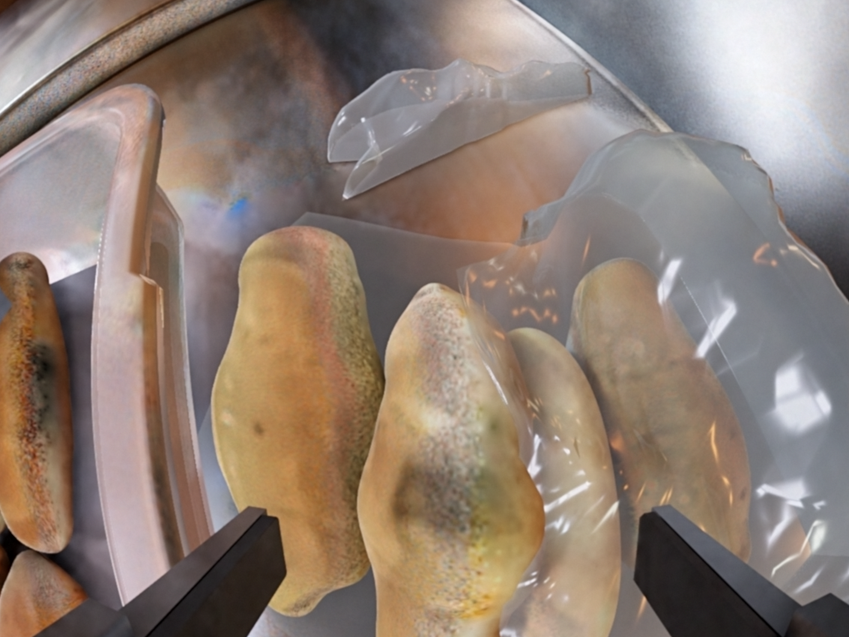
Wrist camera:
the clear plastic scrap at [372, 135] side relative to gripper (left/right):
Left
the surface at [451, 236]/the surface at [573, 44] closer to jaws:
The surface at [451, 236]
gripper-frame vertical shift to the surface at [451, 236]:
Up 8.0 cm
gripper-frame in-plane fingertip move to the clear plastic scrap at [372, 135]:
Left 4.0 cm, up 12.8 cm
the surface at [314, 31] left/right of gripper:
Left
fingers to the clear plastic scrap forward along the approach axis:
12.0 cm
